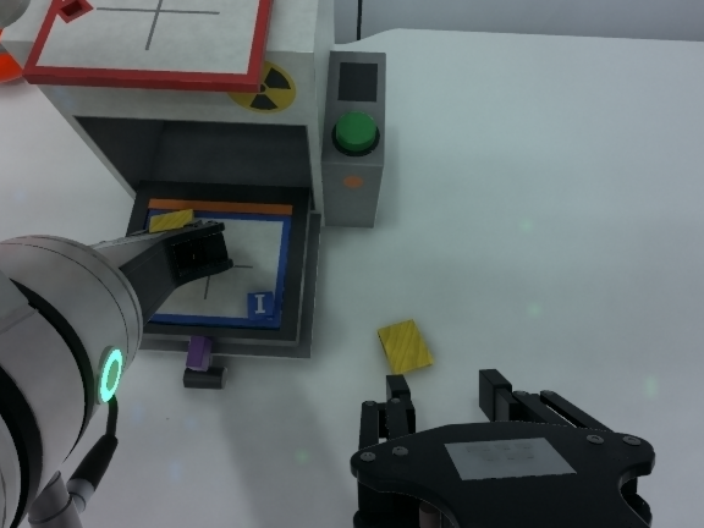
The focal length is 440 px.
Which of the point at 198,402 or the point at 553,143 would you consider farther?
the point at 553,143

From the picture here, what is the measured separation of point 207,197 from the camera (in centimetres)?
31.0

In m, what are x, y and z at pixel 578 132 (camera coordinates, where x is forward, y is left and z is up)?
(0.398, -0.201, 0.117)

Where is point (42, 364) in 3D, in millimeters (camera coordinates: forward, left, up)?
(85, 62, -20)

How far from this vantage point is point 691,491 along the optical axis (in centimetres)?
29.1

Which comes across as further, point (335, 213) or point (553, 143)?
point (553, 143)

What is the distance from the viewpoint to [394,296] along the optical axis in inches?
13.18

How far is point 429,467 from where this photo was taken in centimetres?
12.6

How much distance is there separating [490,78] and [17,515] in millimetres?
449

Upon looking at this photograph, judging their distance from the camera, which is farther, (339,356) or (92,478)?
(339,356)

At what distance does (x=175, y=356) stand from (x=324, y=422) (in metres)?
0.117

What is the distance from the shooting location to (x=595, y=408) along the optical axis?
0.309 meters

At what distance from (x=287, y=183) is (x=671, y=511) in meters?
0.338

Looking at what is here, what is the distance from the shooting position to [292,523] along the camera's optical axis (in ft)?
0.905

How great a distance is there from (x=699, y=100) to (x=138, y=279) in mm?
499

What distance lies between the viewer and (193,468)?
0.286m

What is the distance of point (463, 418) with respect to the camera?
0.303 metres
